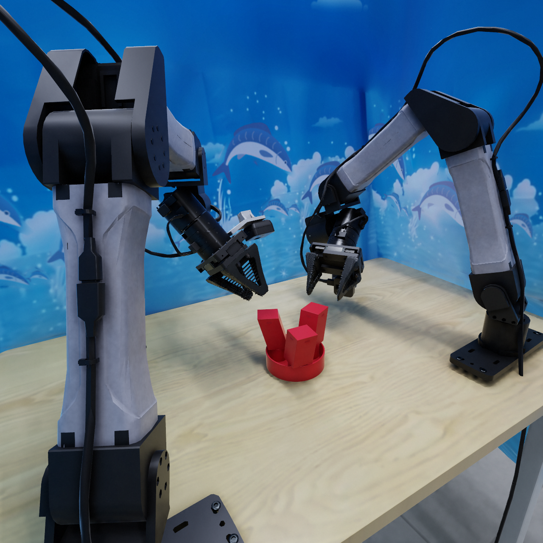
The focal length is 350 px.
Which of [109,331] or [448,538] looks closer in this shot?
[109,331]

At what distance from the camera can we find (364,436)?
0.466 m

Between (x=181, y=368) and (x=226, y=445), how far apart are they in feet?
0.639

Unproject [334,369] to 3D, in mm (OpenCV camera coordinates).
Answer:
(107, 166, 599)

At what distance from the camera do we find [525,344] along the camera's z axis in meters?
0.612

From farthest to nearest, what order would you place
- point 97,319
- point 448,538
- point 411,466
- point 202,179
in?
point 448,538 → point 202,179 → point 411,466 → point 97,319

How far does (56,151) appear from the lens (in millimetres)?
261

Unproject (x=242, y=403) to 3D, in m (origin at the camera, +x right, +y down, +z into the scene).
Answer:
(-0.044, 0.198, 0.530)

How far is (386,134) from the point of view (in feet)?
2.027

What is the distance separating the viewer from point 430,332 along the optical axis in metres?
0.696

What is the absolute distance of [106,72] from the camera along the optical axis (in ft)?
1.036

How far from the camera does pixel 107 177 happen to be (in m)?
0.277

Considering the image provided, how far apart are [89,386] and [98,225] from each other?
116mm

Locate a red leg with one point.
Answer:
(274,333)

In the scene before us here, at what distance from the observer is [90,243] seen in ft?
0.829

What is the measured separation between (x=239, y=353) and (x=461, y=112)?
527mm

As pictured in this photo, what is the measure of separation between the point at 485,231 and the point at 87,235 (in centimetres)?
55.8
